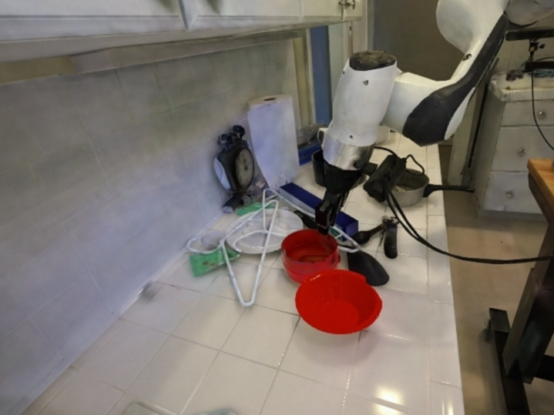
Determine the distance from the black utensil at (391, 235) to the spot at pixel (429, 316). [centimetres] 23 cm.
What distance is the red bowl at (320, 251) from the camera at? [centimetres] 67 cm.
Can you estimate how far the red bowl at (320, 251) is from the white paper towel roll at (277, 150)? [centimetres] 46 cm.
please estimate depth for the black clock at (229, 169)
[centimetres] 89 cm.
